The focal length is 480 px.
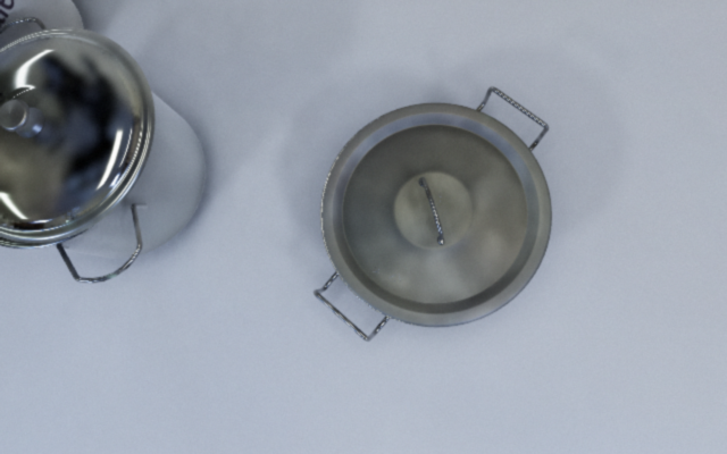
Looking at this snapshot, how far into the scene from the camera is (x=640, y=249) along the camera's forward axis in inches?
9.37

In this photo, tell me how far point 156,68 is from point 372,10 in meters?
0.130

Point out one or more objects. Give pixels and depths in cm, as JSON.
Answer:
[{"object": "silver lid", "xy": [474, 213], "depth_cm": 20.9}, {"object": "silver pot", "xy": [170, 206], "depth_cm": 23.5}]

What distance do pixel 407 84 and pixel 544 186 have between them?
9.9 centimetres

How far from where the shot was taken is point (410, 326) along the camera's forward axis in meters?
0.242

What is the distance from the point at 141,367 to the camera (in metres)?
0.252

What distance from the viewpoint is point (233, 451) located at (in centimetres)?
24.0

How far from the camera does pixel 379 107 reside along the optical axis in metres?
0.264

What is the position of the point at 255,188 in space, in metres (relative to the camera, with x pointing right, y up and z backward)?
(-0.059, 0.021, -0.263)

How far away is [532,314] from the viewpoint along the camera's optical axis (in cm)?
23.7

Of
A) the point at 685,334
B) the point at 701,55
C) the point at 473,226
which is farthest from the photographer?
the point at 701,55

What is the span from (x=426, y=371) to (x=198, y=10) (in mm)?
243

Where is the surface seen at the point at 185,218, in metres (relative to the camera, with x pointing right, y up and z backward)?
(-0.094, 0.004, -0.254)

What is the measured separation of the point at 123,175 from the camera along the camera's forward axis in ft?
0.631

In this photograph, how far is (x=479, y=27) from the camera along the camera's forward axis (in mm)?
267

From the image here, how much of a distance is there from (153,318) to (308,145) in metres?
0.124

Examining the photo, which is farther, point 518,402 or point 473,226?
point 518,402

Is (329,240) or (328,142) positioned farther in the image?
(328,142)
